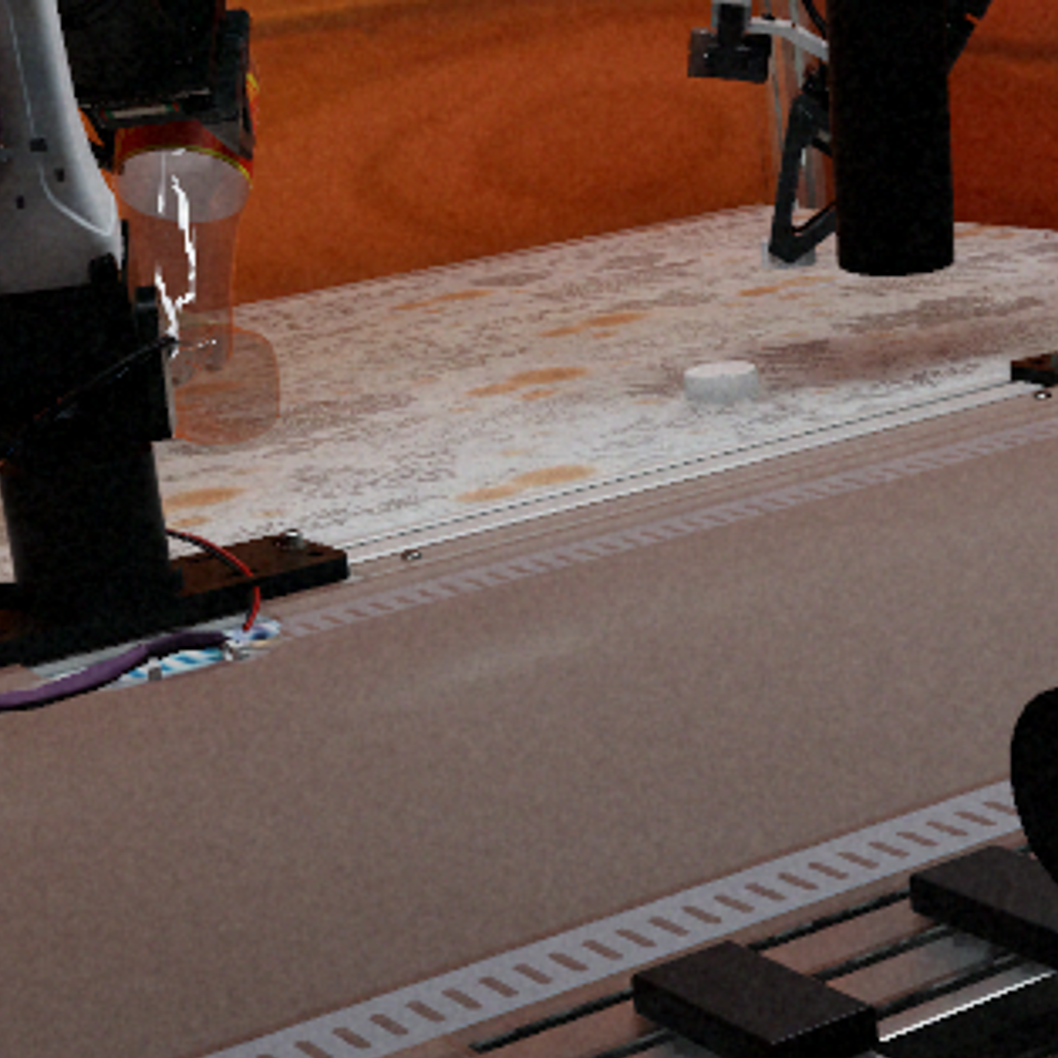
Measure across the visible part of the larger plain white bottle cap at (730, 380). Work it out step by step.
Physical size: about 3.9 cm
Edge pixels: (684, 387), (757, 377)
Apparent size = sqrt((757 - 684)^2 + (387 - 377)^2) = 74 px
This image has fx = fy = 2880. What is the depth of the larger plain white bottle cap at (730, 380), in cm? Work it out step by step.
Depth = focal length * physical size / apparent size = 2880 * 3.9 / 74 = 151.8 cm
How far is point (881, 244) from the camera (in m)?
0.66
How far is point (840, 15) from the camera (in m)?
0.65
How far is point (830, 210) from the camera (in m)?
1.48
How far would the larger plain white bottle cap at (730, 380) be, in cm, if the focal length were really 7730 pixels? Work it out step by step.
Depth = focal length * physical size / apparent size = 7730 * 3.9 / 74 = 407.4 cm
